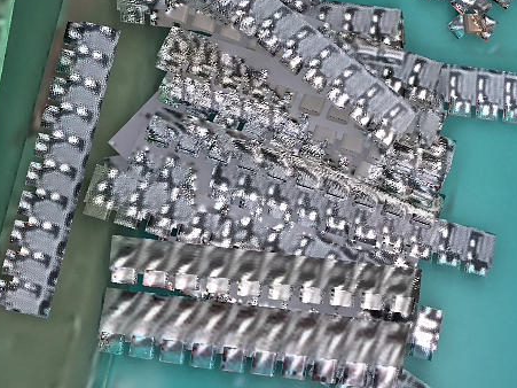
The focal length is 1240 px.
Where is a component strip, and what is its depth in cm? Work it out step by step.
Position in the image: (503, 85)
Endpoints: (478, 118), (485, 69)
Apparent size = √((485 − 478)² + (118 − 69)²) = 49 px
True size ≈ 1.9 cm
Depth = focal length × true size / apparent size = 1240 × 1.9 / 49 = 48.1 cm
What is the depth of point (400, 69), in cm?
46.2
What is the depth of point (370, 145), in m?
0.46
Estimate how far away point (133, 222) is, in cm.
43.8
